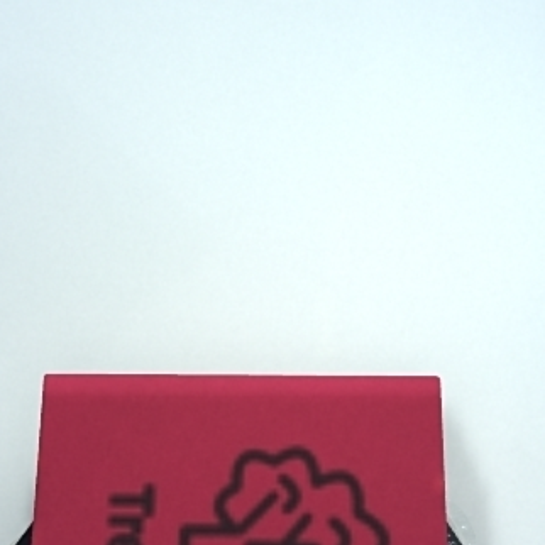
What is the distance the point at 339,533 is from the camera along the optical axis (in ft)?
0.281

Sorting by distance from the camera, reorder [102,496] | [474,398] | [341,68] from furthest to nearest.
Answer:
[341,68] > [474,398] > [102,496]

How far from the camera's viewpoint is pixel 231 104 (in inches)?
6.38

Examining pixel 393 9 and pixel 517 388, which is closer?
pixel 517 388

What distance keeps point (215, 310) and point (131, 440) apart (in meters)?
0.062

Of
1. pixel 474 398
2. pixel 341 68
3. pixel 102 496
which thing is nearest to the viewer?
pixel 102 496

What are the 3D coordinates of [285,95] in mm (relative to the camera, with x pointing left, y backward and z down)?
(-3, -163, -38)

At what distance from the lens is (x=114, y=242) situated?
0.153 meters

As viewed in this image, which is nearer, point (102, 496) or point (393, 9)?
point (102, 496)

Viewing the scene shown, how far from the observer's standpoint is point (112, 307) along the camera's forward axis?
0.149 metres

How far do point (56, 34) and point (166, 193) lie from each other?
0.045 metres

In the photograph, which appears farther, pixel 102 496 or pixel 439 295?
pixel 439 295

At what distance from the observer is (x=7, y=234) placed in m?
0.154

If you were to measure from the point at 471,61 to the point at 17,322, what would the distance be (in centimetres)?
11.0

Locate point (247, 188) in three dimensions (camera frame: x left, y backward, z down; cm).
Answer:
(0.5, -15.6, -1.7)

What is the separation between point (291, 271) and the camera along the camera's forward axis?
151 mm

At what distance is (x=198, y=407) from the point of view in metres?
0.090

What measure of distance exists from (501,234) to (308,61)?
56 millimetres

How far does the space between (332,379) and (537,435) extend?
69mm

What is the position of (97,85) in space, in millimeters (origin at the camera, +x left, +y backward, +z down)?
(38, -164, -40)

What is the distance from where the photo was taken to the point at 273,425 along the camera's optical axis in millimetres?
89

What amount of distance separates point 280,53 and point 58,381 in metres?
0.100

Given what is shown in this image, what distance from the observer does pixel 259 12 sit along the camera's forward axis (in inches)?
6.64
